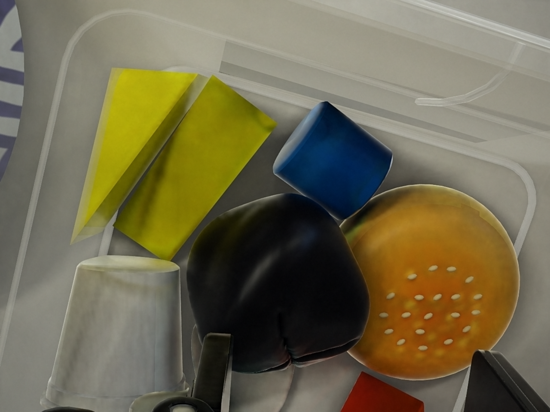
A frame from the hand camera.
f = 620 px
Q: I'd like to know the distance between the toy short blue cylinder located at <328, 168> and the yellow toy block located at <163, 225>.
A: 6.2 cm
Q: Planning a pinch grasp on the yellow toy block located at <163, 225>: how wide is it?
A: 2.4 cm
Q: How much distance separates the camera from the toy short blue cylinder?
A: 19.5 cm
